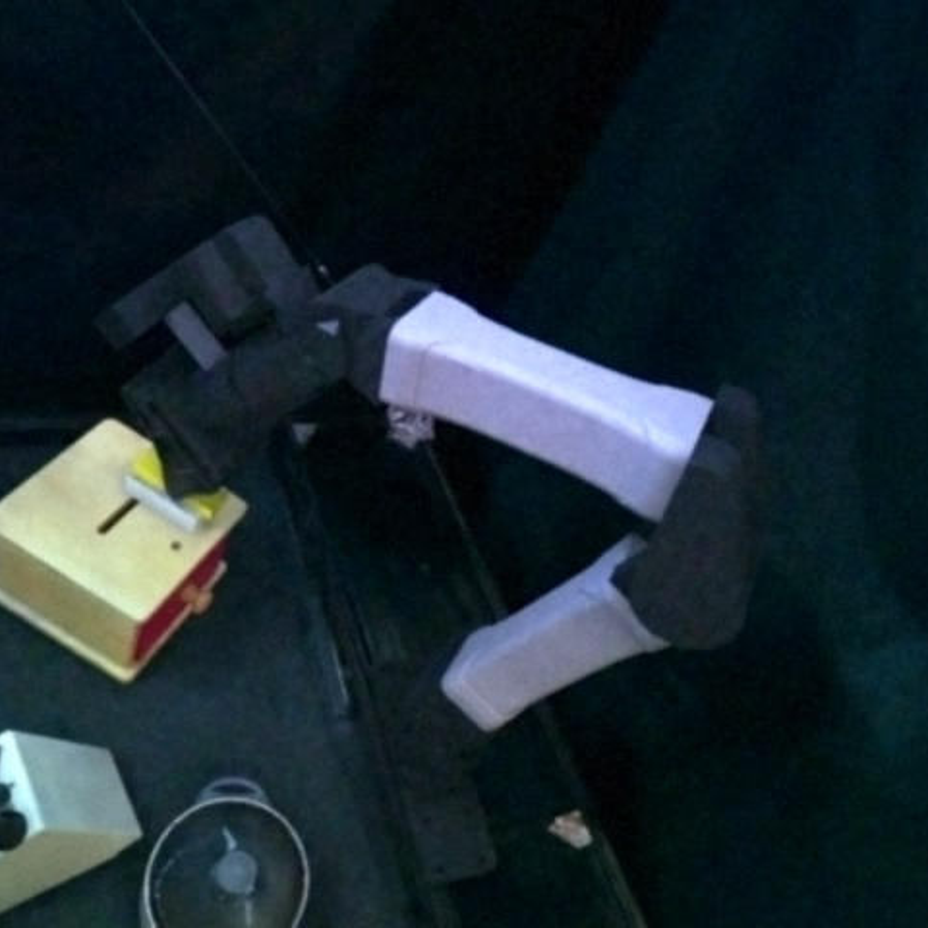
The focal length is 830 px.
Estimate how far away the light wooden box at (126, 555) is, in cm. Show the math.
Actual size ≈ 17.9 cm
Opposite edges: (19, 487), (206, 607)
Size in pixels = √((206 − 19)² + (607 − 487)²) = 222 px
Depth = focal length × actual size / size in pixels = 830 × 17.9 / 222 = 66.9 cm
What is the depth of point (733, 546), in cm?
42.5
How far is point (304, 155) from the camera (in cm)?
70.3
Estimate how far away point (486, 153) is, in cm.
76.8
